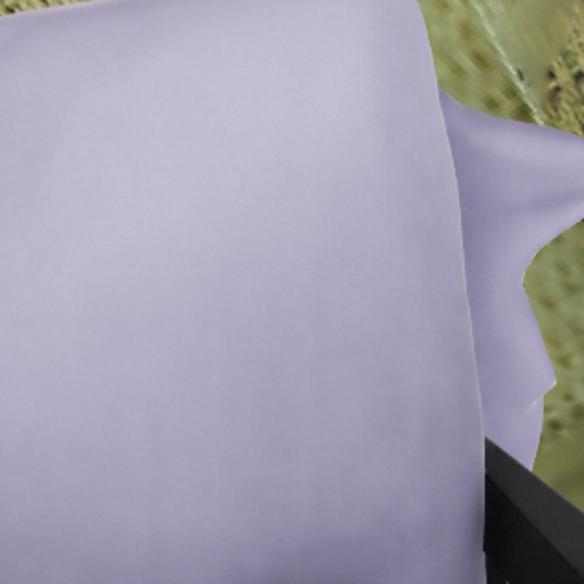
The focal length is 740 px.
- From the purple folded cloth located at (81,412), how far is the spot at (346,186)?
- Estimated: 1.3in.
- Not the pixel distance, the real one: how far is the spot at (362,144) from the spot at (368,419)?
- Around 1.0in, point to point.
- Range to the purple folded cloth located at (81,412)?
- Depth: 2.7in.
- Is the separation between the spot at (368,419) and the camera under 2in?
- No
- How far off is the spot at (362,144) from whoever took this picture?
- Somewhere near 2.7in.
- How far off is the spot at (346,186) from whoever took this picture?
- Looks like 2.7in.
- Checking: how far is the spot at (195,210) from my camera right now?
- 2.6in.
